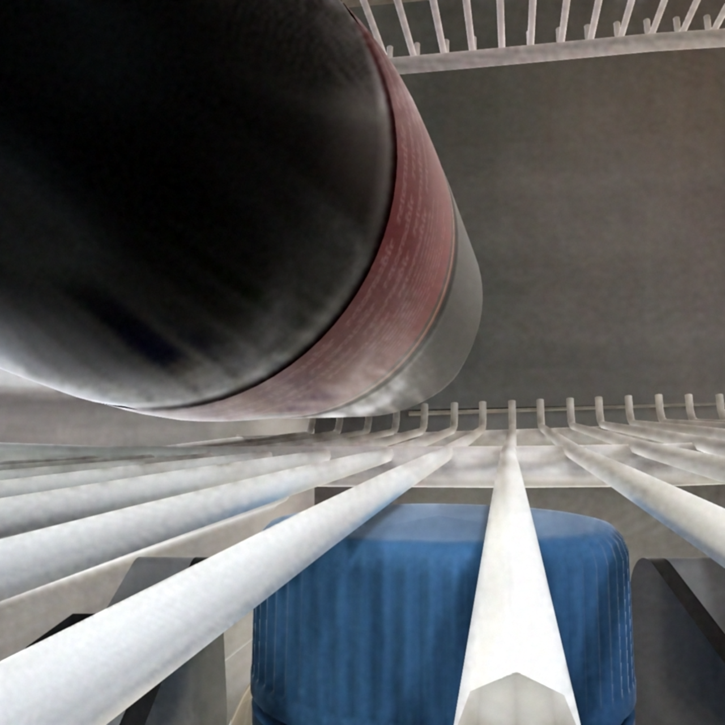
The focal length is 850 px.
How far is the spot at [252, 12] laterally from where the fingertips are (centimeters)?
left: 2
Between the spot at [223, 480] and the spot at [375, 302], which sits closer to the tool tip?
spot at [223, 480]
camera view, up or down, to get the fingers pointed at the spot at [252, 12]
up
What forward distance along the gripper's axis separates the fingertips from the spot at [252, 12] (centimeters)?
4
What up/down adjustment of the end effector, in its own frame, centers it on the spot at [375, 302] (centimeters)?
up: 2
